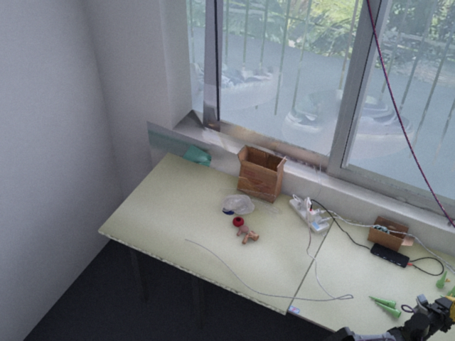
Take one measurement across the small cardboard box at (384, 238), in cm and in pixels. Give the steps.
Actual span ~ 18.3 cm
Edge pixels: (368, 235), (412, 245)
Span in the image = sqrt((412 - 368)**2 + (245 - 235)**2) = 45 px
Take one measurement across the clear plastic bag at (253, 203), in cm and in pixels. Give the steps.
Actual span ~ 23.9 cm
Edge pixels: (222, 199), (275, 206)
Span in the image = sqrt((275 - 222)**2 + (206 - 199)**2) = 53 px
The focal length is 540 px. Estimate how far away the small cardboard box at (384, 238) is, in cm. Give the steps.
Distance from the camera = focal length * actual span / span in the image = 540 * 18.3 / 45 = 219.6 cm
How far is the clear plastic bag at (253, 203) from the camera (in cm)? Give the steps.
Distance from the camera = focal length * actual span / span in the image = 540 * 23.9 / 53 = 243.5 cm
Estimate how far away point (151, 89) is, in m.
2.523
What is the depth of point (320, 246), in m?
2.321
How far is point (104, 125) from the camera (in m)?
2.823
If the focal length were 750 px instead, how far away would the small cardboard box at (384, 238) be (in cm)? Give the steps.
Distance from the camera = focal length * actual span / span in the image = 750 * 18.3 / 45 = 305.0 cm
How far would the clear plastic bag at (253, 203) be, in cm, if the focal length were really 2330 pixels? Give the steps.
Distance from the camera = focal length * actual span / span in the image = 2330 * 23.9 / 53 = 1050.7 cm
